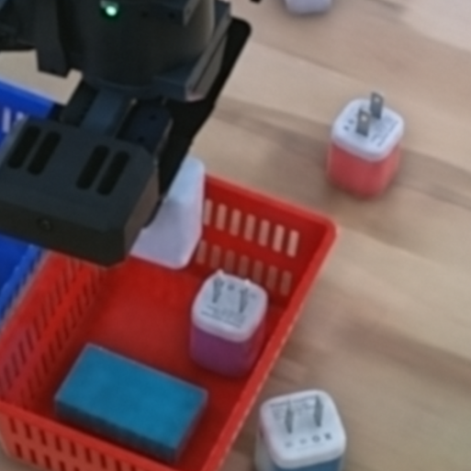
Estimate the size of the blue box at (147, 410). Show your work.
Physical size ~ 6.0 cm
Edge pixels: (67, 377), (194, 430)
Apparent size = sqrt((194 - 67)**2 + (430 - 377)**2) = 138 px
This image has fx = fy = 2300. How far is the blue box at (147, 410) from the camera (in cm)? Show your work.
Depth = focal length * physical size / apparent size = 2300 * 6.0 / 138 = 100.0 cm
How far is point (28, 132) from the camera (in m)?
0.87
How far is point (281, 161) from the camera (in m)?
1.11
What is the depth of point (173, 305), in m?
1.05
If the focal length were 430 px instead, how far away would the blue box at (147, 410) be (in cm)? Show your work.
Depth = focal length * physical size / apparent size = 430 * 6.0 / 138 = 18.7 cm
